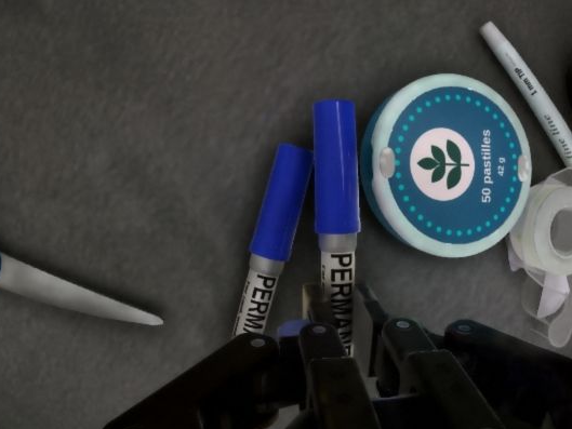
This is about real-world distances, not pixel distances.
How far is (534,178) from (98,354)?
0.766ft

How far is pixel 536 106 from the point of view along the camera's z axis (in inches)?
7.18

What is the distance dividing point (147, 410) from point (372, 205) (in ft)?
0.42

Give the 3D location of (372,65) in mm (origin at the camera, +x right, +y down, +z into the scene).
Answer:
(39, -68, 184)

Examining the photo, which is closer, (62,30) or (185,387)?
(185,387)

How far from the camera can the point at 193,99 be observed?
0.18 m

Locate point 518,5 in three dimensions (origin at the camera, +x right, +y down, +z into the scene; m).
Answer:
(0.124, -0.112, 0.187)

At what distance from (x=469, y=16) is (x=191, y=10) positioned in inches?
5.26

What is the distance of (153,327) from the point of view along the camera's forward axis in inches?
7.30

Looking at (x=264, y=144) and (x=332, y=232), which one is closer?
(x=332, y=232)

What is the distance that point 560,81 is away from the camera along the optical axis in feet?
0.63

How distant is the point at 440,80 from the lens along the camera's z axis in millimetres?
166

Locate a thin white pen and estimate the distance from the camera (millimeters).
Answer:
(500, 43), 178 millimeters

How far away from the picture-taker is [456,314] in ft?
0.64

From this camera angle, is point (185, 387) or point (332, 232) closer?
point (185, 387)

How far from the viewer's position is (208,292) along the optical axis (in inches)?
7.34

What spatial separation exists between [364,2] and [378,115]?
0.06 meters

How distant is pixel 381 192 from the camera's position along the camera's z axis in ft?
0.55
